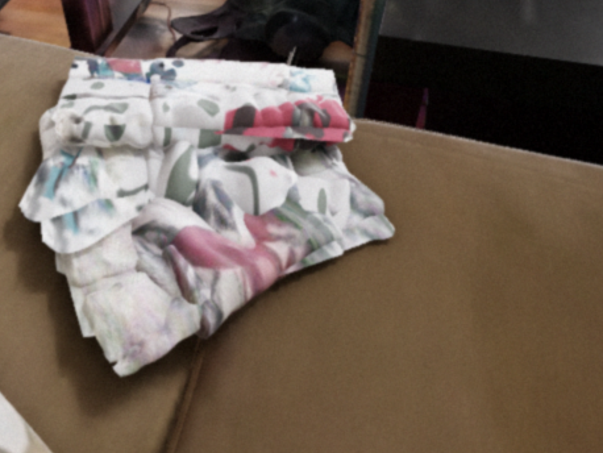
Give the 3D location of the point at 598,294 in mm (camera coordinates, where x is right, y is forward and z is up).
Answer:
(155, 394, -33)

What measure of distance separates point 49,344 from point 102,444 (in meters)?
0.059

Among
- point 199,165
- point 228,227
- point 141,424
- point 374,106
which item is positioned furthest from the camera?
point 374,106

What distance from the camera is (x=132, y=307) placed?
0.328m

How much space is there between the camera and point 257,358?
0.342 meters

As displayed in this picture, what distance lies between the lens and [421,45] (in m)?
0.577

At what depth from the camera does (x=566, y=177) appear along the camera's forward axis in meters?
0.471

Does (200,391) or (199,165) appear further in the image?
(199,165)

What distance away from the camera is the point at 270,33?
116.4 centimetres

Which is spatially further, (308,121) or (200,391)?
(308,121)

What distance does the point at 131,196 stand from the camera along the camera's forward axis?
1.236 ft

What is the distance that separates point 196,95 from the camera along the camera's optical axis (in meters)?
0.415

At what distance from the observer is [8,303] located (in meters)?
0.336

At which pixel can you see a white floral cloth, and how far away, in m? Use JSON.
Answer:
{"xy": [188, 153], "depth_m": 0.389}

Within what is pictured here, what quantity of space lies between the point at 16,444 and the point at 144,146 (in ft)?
0.660

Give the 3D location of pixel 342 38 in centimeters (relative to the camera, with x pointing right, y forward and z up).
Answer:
(7.4, 117.4, 34.8)

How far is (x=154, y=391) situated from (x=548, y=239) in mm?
246

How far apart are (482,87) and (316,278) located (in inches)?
12.32
